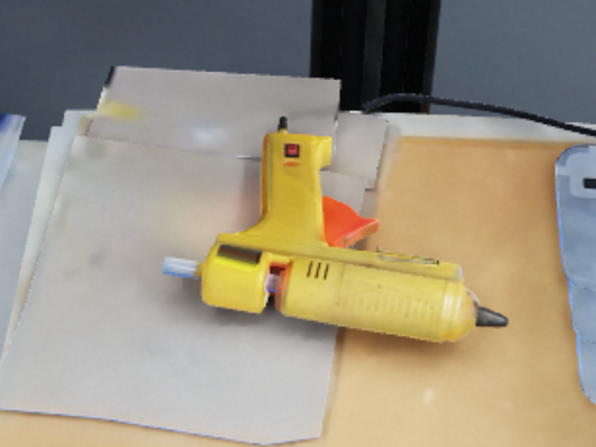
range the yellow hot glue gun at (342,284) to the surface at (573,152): 23.6 cm.
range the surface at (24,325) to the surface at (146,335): 7.6 cm.
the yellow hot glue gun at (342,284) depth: 97.0 cm.
